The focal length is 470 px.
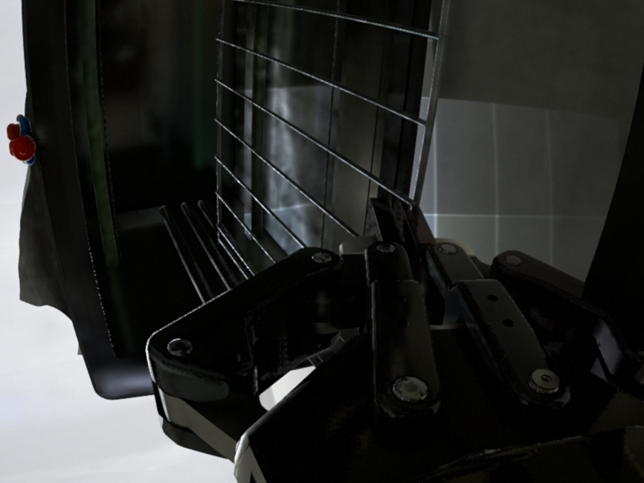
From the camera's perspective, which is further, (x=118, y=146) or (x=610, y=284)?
(x=118, y=146)

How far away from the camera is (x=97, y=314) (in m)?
0.233

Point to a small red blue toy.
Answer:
[20, 138]

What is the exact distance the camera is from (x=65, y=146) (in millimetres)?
187

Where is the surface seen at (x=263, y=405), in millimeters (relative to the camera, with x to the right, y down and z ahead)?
(-87, 245, 667)

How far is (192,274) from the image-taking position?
1.081ft

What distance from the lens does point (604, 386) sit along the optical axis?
0.268 ft

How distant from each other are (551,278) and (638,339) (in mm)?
31

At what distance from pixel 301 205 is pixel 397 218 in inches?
6.40

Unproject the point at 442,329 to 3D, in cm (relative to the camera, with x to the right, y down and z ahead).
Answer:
(2.7, 2.0, 10.1)

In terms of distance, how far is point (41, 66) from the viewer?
16.6 centimetres

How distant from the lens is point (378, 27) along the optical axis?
21.2 centimetres

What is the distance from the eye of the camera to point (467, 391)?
83mm

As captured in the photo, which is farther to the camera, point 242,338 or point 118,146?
point 118,146

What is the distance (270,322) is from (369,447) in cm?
4.3

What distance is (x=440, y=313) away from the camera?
0.129 metres

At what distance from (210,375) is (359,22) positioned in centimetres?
18.5

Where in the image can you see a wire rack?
(427, 125)
